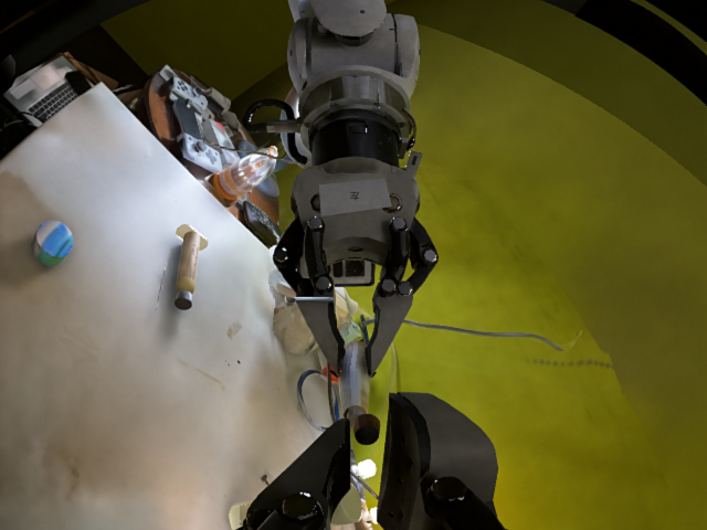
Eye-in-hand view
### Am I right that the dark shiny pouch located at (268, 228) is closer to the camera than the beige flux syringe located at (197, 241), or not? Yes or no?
No

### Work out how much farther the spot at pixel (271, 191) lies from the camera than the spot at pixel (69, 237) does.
51.1cm

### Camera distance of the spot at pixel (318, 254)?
17.7cm

